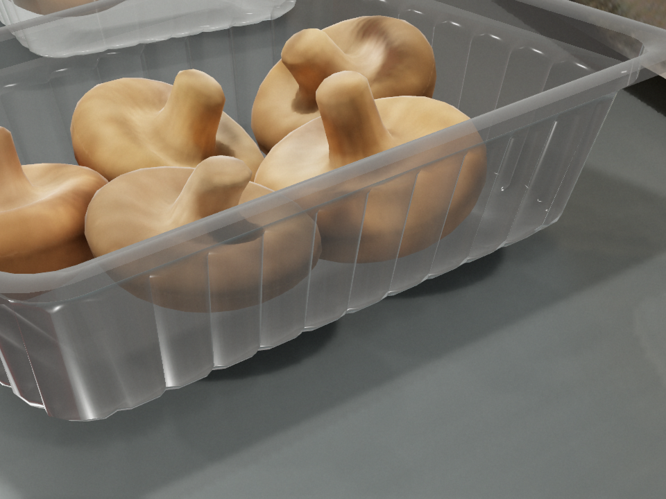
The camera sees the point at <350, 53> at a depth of 41 cm.
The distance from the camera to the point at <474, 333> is 34 cm.
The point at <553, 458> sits 30 cm from the camera.
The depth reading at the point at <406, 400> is 32 cm.
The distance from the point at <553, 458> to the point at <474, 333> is 5 cm.
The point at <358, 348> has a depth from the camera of 34 cm.
